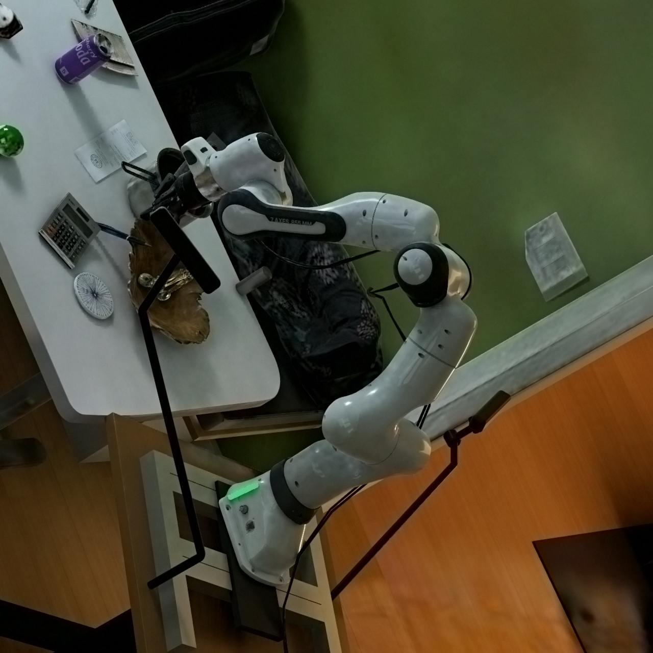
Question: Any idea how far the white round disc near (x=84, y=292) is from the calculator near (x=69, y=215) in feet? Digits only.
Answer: 0.6

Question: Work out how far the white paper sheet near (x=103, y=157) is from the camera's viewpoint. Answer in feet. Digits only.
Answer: 15.1

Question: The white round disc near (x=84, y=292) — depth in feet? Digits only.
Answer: 14.1

